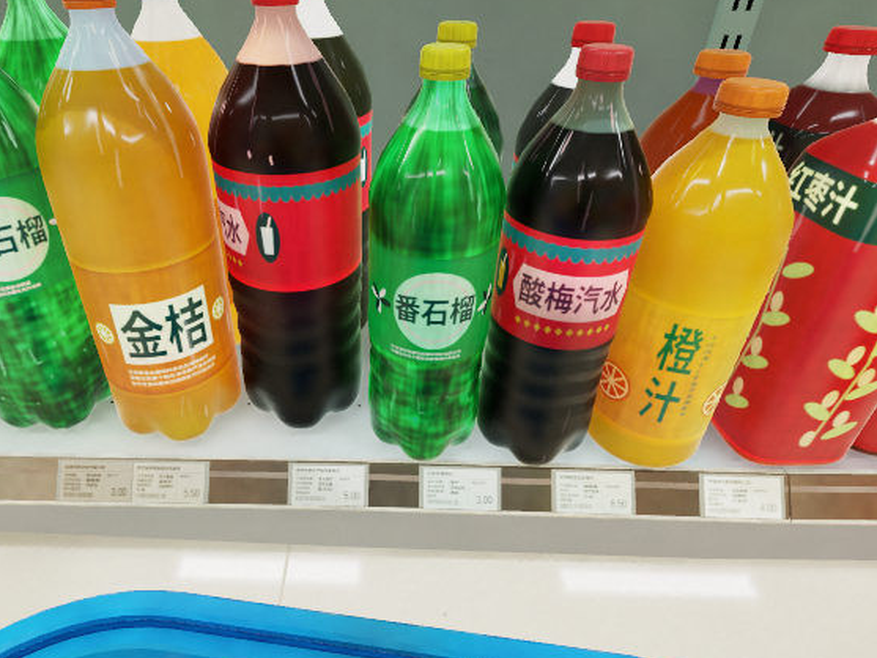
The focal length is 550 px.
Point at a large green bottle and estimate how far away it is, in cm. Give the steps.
Position in the image: (430, 271)
Opposite edges: (368, 269), (495, 269)
Size in the image = 495 - 368 = 127 px
Real size ≈ 8.4 cm
Depth = focal length · real size / size in the image = 550 · 8.4 / 127 = 36.4 cm
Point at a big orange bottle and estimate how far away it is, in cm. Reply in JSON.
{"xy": [96, 188], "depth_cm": 33.4}
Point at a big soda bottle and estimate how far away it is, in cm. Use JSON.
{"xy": [282, 229], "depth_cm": 36.3}
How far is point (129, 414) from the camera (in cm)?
44.2
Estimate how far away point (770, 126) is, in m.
0.438
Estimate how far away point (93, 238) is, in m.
0.352
